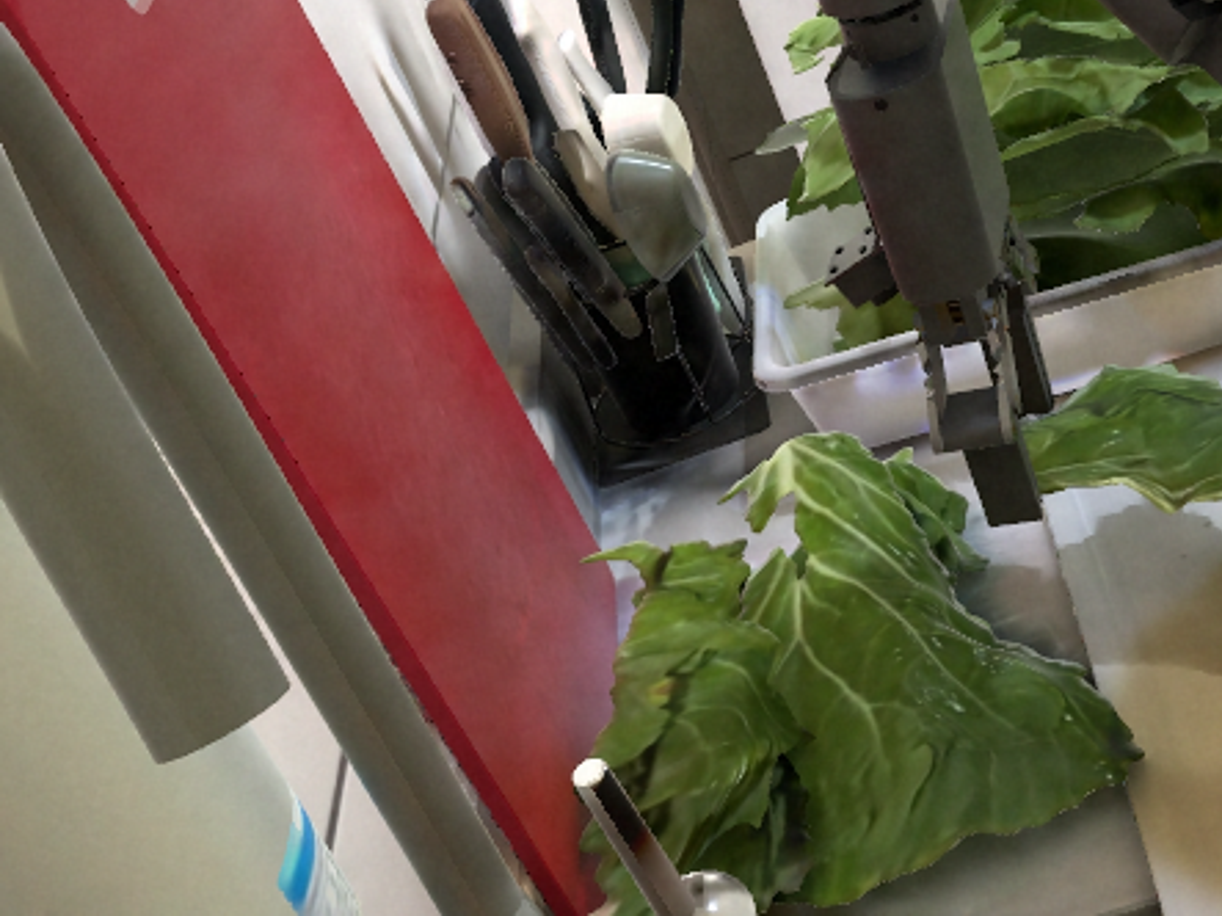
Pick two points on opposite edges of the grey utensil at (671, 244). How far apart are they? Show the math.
Real size ≈ 4.3 cm
Edge pixels: (634, 256), (708, 233)
Size in pixels = √((708 − 634)² + (256 − 233)²) = 77 px
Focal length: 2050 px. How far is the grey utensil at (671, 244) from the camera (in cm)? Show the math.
Depth = focal length × real size ÷ size in pixels = 2050 × 4.3 ÷ 77 = 114.5 cm
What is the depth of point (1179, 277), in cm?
101.0
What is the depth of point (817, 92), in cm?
222.0
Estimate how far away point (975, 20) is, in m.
1.013
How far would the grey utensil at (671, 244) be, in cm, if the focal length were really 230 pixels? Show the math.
Depth = focal length × real size ÷ size in pixels = 230 × 4.3 ÷ 77 = 12.8 cm
